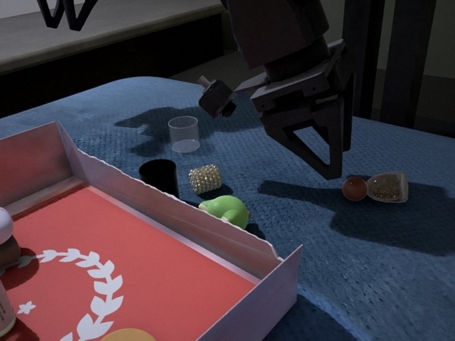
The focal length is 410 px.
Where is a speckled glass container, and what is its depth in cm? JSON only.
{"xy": [398, 190], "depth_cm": 37.9}
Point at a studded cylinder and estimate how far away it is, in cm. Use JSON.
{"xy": [198, 178], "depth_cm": 41.5}
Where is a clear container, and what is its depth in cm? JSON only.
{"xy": [188, 132], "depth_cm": 50.0}
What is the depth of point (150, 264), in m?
0.337
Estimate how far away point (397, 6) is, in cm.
73.0
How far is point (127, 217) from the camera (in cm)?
39.6
